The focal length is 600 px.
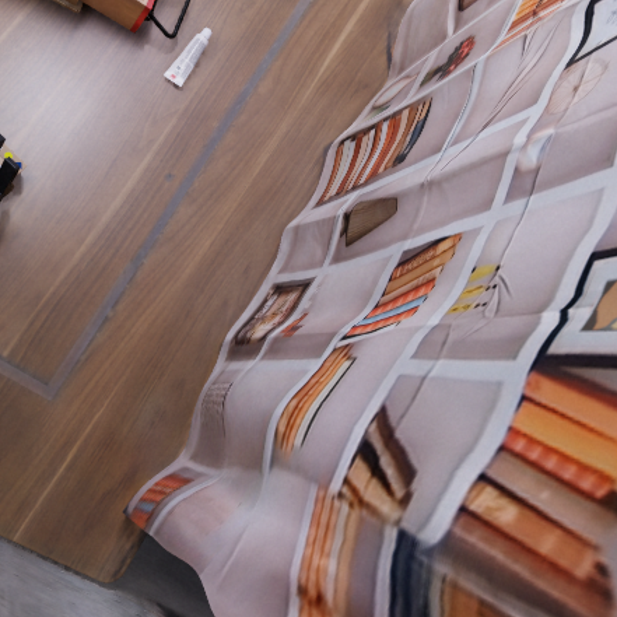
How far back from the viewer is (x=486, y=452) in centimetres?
42.7

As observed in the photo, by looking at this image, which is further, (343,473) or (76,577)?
(76,577)

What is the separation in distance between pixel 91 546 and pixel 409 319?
0.679 m

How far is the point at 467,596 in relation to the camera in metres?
0.348

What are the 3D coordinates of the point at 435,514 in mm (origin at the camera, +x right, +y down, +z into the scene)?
(87, 140, 405)

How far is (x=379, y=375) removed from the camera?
1.925 feet

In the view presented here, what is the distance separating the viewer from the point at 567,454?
15.05 inches

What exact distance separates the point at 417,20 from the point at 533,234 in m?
0.857

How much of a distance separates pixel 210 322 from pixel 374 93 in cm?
60.7

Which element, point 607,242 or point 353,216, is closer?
point 607,242

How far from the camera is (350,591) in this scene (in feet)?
1.413

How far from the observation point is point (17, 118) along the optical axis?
966mm

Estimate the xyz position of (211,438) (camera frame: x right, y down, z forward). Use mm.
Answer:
(-154, 208, 943)

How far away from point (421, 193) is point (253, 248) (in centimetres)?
42.0

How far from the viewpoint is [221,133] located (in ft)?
3.699

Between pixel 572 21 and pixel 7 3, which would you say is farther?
pixel 7 3

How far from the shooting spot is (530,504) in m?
0.372

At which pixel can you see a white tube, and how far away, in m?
[192,53], 1.092 m
